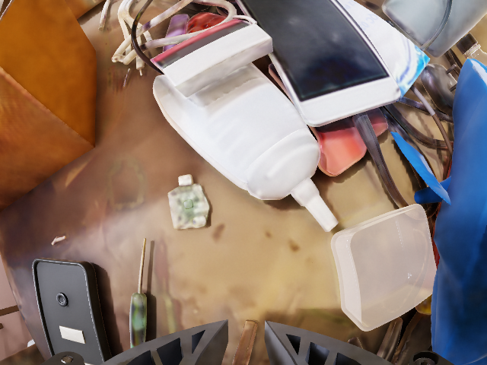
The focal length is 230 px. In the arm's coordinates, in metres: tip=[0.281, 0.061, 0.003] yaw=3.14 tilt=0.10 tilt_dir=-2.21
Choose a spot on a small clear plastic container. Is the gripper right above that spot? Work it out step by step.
Small clear plastic container: at (372, 268)
Going straight down, the gripper lands at: (241, 317)
Offset right in the picture: about 0.080 m
Offset up in the picture: about 0.023 m
Picture right, in the arm's axes = (cos(yaw), sin(yaw)) = (cos(3.14), sin(3.14)) = (-1.000, 0.002)
Picture up, in the arm's axes = (-sin(yaw), cos(yaw)) = (-0.002, -1.000)
Move = offset right * picture right + offset up * picture up = 0.080 * (-1.000, 0.002) + 0.023 * (-0.002, -1.000) = (-0.080, -0.023) m
Target = tip + move = (0.281, 0.061) + (-0.080, -0.023) = (0.201, 0.038) m
Distance to move = sqrt((-0.080)^2 + (-0.023)^2) = 0.083 m
Lined up (within 0.02 m)? 0.083 >= 0.02, so no
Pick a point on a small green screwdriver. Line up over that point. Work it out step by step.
Small green screwdriver: at (135, 321)
Going straight down, the gripper lands at: (241, 317)
Offset right in the picture: about -0.059 m
Offset up in the picture: about -0.002 m
Picture right, in the arm's axes = (cos(yaw), sin(yaw)) = (cos(3.14), sin(3.14)) = (-1.000, 0.002)
Picture up, in the arm's axes = (-sin(yaw), cos(yaw)) = (-0.002, -1.000)
Move = offset right * picture right + offset up * picture up = -0.059 * (-1.000, 0.002) + (-0.002) * (-0.002, -1.000) = (0.059, 0.002) m
Target = tip + move = (0.281, 0.061) + (0.059, 0.002) = (0.340, 0.063) m
Distance to move = sqrt(0.059^2 + 0.002^2) = 0.059 m
Lined up already (within 0.02 m)? 0.059 >= 0.02, so no
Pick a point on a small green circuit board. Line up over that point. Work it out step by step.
Small green circuit board: at (184, 216)
Going straight down, the gripper lands at: (241, 317)
Offset right in the picture: about -0.031 m
Offset up in the picture: about 0.058 m
Picture right, in the arm's axes = (cos(yaw), sin(yaw)) = (cos(3.14), sin(3.14)) = (-1.000, 0.002)
Picture up, in the arm's axes = (-sin(yaw), cos(yaw)) = (-0.002, -1.000)
Move = offset right * picture right + offset up * picture up = -0.031 * (-1.000, 0.002) + 0.058 * (-0.002, -1.000) = (0.031, -0.058) m
Target = tip + move = (0.281, 0.061) + (0.031, -0.058) = (0.312, 0.003) m
Distance to move = sqrt(0.031^2 + (-0.058)^2) = 0.066 m
Lined up already (within 0.02 m)? 0.066 >= 0.02, so no
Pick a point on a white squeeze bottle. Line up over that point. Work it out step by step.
White squeeze bottle: at (221, 70)
Going straight down, the gripper lands at: (241, 317)
Offset right in the picture: about -0.012 m
Offset up in the picture: about 0.128 m
Picture right, in the arm's axes = (cos(yaw), sin(yaw)) = (cos(3.14), sin(3.14)) = (-1.000, 0.002)
Picture up, in the arm's axes = (-sin(yaw), cos(yaw)) = (-0.002, -1.000)
Move = offset right * picture right + offset up * picture up = -0.012 * (-1.000, 0.002) + 0.128 * (-0.002, -1.000) = (0.012, -0.128) m
Target = tip + move = (0.281, 0.061) + (0.012, -0.128) = (0.293, -0.067) m
Distance to move = sqrt(0.012^2 + (-0.128)^2) = 0.129 m
Lined up already (within 0.02 m)? 0.129 >= 0.02, so no
